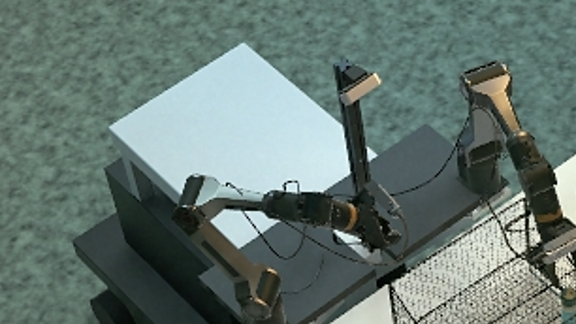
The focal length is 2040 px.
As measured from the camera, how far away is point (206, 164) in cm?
464.6

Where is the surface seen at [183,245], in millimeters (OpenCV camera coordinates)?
(-246, 197, 4807)

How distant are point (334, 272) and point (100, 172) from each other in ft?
5.023

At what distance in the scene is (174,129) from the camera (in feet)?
15.540

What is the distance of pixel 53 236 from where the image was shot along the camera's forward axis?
220.31 inches

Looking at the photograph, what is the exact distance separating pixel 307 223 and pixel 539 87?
1.971 metres

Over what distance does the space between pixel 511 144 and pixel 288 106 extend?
85.1cm

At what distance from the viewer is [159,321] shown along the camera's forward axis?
502.2 centimetres

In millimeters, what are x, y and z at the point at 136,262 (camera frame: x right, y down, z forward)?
(-383, 254, 5160)

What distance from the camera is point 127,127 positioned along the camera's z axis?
15.619ft

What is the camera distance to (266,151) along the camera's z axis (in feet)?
15.255

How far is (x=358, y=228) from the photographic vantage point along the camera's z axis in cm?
398.3

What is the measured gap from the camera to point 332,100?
19.051ft

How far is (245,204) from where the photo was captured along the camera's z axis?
3952 millimetres

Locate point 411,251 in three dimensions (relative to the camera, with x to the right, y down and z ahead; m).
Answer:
(0.266, 0.193, 4.386)
